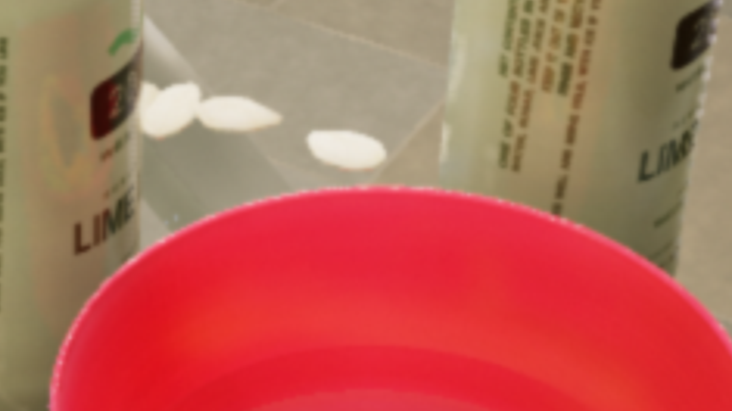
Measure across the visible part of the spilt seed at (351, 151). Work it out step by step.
True size ≈ 1.6 cm
Edges: (311, 151), (385, 151)
Size in pixels = 385 - 311 = 74 px
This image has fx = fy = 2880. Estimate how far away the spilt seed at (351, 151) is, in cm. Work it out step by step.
Distance = focal length · true size / size in pixels = 2880 · 1.6 / 74 = 62.3 cm
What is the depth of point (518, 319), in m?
0.534
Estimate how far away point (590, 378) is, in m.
0.528
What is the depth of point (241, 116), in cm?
62.6
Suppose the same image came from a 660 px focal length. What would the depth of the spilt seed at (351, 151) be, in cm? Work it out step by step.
Distance = focal length · true size / size in pixels = 660 · 1.6 / 74 = 14.3 cm
